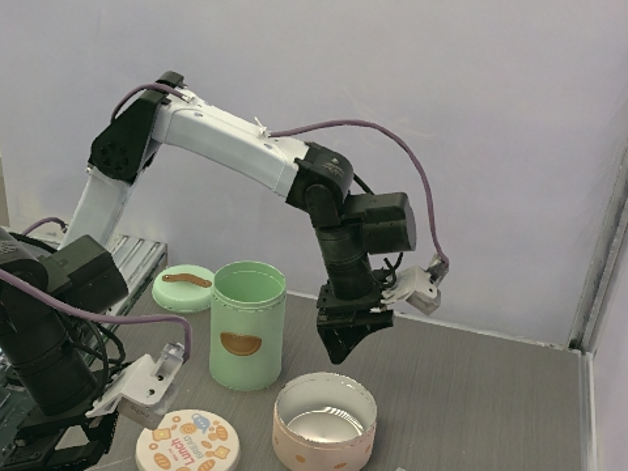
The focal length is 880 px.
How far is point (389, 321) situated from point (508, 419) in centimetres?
29.2

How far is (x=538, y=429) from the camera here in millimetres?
1251

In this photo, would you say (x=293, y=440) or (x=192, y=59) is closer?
(x=293, y=440)

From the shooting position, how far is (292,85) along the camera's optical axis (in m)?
1.357

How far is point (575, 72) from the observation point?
124.2 centimetres

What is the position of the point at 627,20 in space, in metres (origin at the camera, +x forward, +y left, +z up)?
(1.188, -0.427, 0.293)

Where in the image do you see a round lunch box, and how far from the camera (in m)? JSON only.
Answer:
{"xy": [309, 425], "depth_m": 1.211}

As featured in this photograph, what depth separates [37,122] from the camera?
59.26 inches

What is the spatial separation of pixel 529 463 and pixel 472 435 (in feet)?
0.281

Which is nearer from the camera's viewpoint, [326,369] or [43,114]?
[326,369]

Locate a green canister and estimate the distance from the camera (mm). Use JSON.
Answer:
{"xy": [250, 336], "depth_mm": 1215}

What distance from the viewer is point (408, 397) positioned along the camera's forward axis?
4.224ft

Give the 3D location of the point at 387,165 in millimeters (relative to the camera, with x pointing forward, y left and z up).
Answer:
(1389, -117, 111)

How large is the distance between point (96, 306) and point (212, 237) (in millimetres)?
735

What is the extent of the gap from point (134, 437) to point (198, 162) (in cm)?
49.2

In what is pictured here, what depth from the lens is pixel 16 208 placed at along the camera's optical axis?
161.6cm

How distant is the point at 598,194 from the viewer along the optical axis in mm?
1330

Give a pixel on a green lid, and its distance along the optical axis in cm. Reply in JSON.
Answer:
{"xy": [166, 291], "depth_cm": 142.4}

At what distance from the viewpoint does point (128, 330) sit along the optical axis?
136.7 cm

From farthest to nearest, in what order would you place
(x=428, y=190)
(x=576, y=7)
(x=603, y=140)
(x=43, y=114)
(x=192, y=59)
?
(x=43, y=114) → (x=192, y=59) → (x=603, y=140) → (x=576, y=7) → (x=428, y=190)
